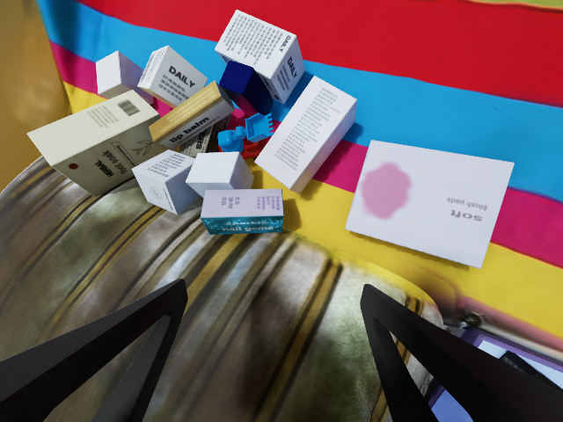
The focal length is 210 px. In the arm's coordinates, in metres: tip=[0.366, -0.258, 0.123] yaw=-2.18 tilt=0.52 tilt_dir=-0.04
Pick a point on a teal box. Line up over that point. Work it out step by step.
Teal box: pixel (226, 210)
Spot straight below the gripper: (302, 262)
Offset right in the image: about -0.059 m
Offset up in the image: about 0.042 m
Image right, in the arm's axes = (cos(yaw), sin(yaw)) = (cos(-2.18), sin(-2.18)) = (-0.572, -0.820)
Image up, in the arm's axes = (-sin(yaw), cos(yaw)) = (0.820, -0.572)
Move = offset right * image right + offset up * image up = -0.059 * (-0.572, -0.820) + 0.042 * (0.820, -0.572) = (0.068, 0.024) m
Goal = tip + move = (0.366, -0.258) + (0.068, 0.024) = (0.434, -0.234) m
Length of the move = sqrt(0.068^2 + 0.024^2) = 0.072 m
Lined up to begin with (within 0.02 m)? 0.072 >= 0.02, so no
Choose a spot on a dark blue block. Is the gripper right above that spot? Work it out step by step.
Dark blue block: pixel (249, 83)
Spot straight below the gripper: (302, 262)
Offset right in the image: about -0.044 m
Offset up in the image: about 0.147 m
Image right, in the arm's axes = (cos(yaw), sin(yaw)) = (cos(-2.18), sin(-2.18)) = (-0.572, -0.820)
Image up, in the arm's axes = (-sin(yaw), cos(yaw)) = (0.820, -0.572)
Move = offset right * image right + offset up * image up = -0.044 * (-0.572, -0.820) + 0.147 * (0.820, -0.572) = (0.146, -0.048) m
Goal = tip + move = (0.366, -0.258) + (0.146, -0.048) = (0.512, -0.306) m
Length of the move = sqrt(0.146^2 + (-0.048)^2) = 0.154 m
Lined up (within 0.02 m)? 0.154 >= 0.02, so no
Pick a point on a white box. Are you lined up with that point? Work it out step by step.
White box: pixel (174, 196)
Spot straight below the gripper: (302, 262)
Offset right in the image: about -0.115 m
Offset up in the image: about 0.054 m
Image right, in the arm's axes = (cos(yaw), sin(yaw)) = (cos(-2.18), sin(-2.18)) = (-0.572, -0.820)
Image up, in the arm's axes = (-sin(yaw), cos(yaw)) = (0.820, -0.572)
Move = offset right * image right + offset up * image up = -0.115 * (-0.572, -0.820) + 0.054 * (0.820, -0.572) = (0.110, 0.063) m
Goal = tip + move = (0.366, -0.258) + (0.110, 0.063) = (0.476, -0.195) m
Length of the move = sqrt(0.110^2 + 0.063^2) = 0.127 m
Lined up (within 0.02 m)? 0.127 >= 0.02, so no
